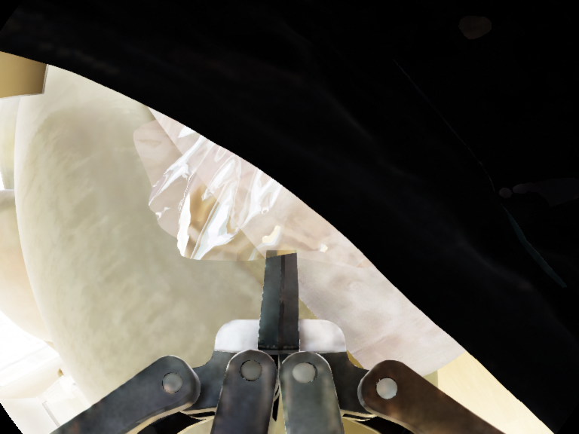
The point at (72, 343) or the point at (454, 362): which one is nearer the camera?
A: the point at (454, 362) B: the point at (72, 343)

B

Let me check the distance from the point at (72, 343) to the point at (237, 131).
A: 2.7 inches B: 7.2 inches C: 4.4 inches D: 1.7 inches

B

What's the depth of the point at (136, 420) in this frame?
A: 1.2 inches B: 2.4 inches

A

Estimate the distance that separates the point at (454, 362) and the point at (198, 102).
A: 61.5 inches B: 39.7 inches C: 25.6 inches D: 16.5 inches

B

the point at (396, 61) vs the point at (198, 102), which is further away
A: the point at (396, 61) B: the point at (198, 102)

A

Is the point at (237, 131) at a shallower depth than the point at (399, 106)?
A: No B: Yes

B

